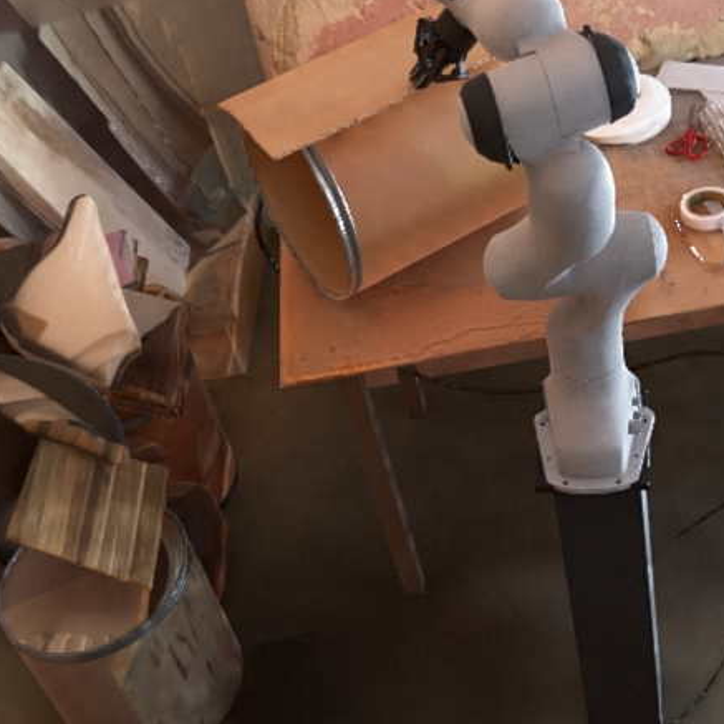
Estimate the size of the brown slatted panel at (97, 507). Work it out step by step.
Actual span ≈ 27.6 cm
Edges: (24, 481), (160, 530)
Apparent span = √((160 − 24)² + (530 − 481)²) = 145 px
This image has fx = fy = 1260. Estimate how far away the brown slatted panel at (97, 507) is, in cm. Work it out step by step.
Depth = focal length × actual span / apparent span = 1260 × 27.6 / 145 = 239.8 cm
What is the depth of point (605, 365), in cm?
186.2
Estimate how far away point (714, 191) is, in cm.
236.0
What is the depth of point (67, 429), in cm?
249.3
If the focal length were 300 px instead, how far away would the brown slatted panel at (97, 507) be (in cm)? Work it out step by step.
Depth = focal length × actual span / apparent span = 300 × 27.6 / 145 = 57.1 cm
